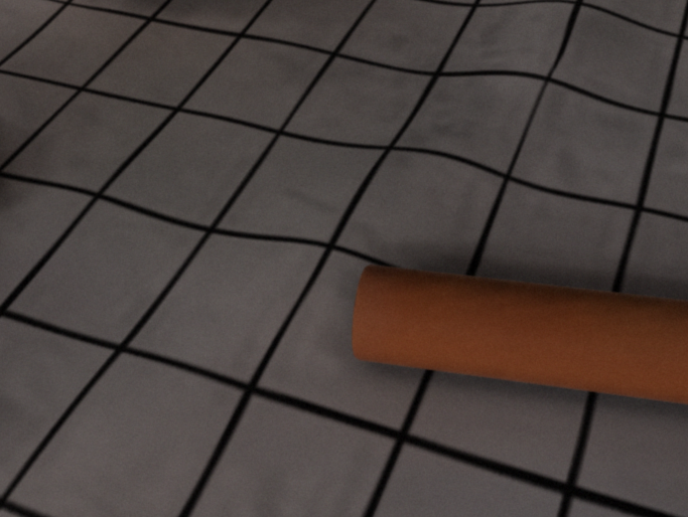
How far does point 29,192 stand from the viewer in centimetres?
27.5

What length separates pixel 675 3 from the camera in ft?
1.093

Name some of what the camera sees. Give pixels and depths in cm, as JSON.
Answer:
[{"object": "brown wooden stick", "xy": [452, 333], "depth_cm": 20.3}]

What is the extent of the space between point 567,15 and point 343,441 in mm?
188

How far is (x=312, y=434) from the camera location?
0.688ft

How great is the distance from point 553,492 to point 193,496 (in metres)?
0.079

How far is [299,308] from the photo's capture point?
232mm

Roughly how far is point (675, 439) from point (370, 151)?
0.125 m

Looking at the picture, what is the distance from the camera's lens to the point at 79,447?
207mm

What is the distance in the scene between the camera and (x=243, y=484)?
7.93 inches

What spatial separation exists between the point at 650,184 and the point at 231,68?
0.486 ft

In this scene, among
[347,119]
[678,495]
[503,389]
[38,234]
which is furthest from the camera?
[347,119]

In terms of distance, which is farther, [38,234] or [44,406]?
[38,234]

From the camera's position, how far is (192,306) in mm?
238

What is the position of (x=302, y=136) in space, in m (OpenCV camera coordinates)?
(-0.014, -0.039, 0.290)

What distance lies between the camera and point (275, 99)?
302mm

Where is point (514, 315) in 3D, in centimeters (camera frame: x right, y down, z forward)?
(3.8, 1.3, 20.1)

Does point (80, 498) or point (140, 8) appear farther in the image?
point (140, 8)
